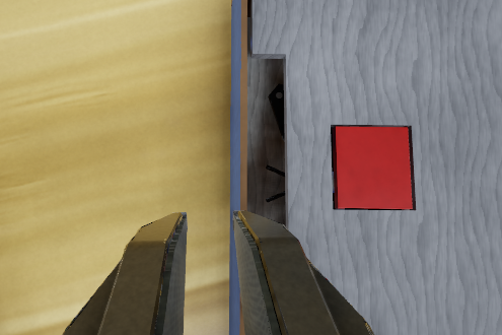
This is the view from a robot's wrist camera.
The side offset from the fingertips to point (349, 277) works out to 5.2 centimeters to the right.
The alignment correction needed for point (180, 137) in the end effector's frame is 1.4 centimeters to the left and 1.4 centimeters down.
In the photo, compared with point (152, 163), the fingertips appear lower.
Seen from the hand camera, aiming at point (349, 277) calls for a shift down.
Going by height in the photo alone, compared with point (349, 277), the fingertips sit higher.
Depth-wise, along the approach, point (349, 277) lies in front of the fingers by 1.6 centimeters.
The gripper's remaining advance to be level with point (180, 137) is 10.3 centimeters.
